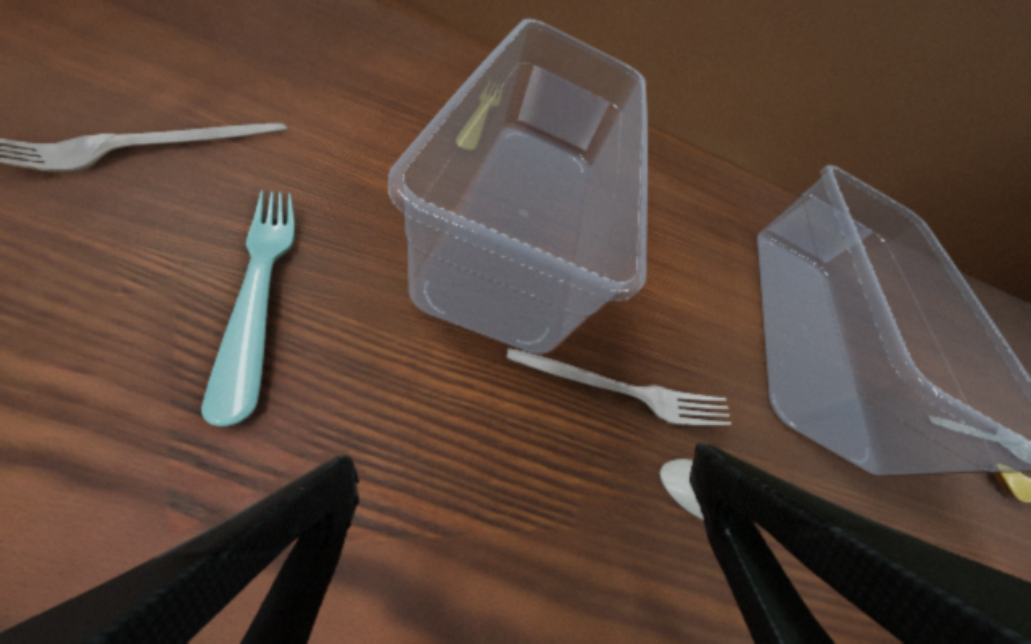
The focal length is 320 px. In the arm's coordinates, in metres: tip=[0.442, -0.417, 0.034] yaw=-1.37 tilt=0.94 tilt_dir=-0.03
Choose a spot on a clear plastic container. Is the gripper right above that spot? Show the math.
Clear plastic container: at (503, 160)
Where the gripper would land: (462, 494)
Offset right in the picture ≈ 0.026 m
Offset up in the picture ≈ 0.316 m
Picture right, in the arm's axes = (cos(yaw), sin(yaw)) = (cos(-1.37), sin(-1.37)) = (0.199, -0.980)
Picture up, in the arm's axes = (-sin(yaw), cos(yaw)) = (0.980, 0.199)
Move = offset right × picture right + offset up × picture up = 0.026 × (0.199, -0.980) + 0.316 × (0.980, 0.199) = (0.315, 0.037) m
Target = tip + move = (0.442, -0.417) + (0.315, 0.037) = (0.757, -0.380) m
Length of the move = √(0.315² + 0.037²) = 0.317 m
Lined up (within 0.02 m)? 0.317 ≥ 0.02, so no
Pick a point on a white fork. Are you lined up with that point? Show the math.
White fork: at (659, 401)
Where the gripper would land: (462, 494)
Offset right in the picture ≈ 0.142 m
Offset up in the picture ≈ 0.058 m
Picture right, in the arm's axes = (cos(yaw), sin(yaw)) = (cos(-1.37), sin(-1.37)) = (0.199, -0.980)
Picture up, in the arm's axes = (-sin(yaw), cos(yaw)) = (0.980, 0.199)
Move = offset right × picture right + offset up × picture up = 0.142 × (0.199, -0.980) + 0.058 × (0.980, 0.199) = (0.085, -0.128) m
Target = tip + move = (0.442, -0.417) + (0.085, -0.128) = (0.527, -0.545) m
Length of the move = √(0.085² + (-0.128)²) = 0.154 m
Lined up (within 0.02 m)? 0.154 ≥ 0.02, so no
